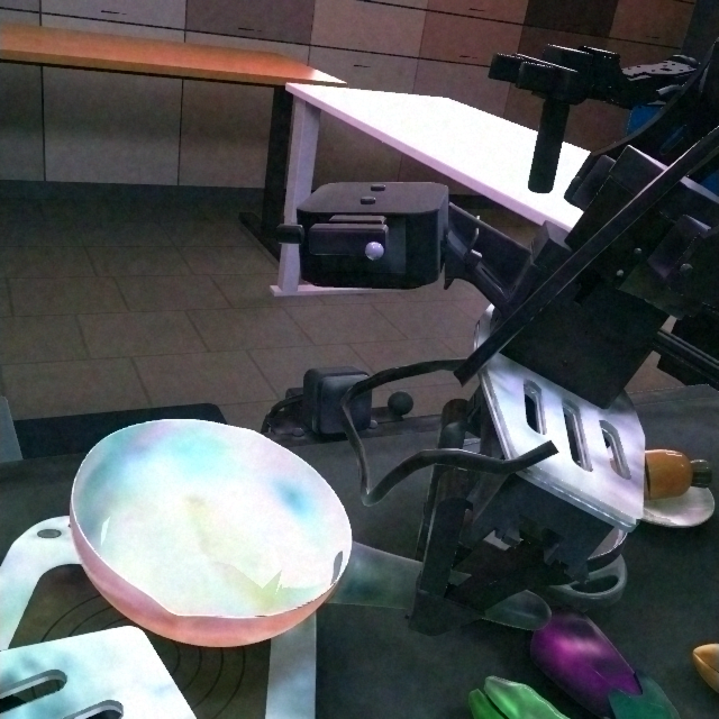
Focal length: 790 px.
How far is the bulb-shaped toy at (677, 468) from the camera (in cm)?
55.0
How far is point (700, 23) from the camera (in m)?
1.791
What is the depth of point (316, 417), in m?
0.581
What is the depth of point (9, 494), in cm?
47.9
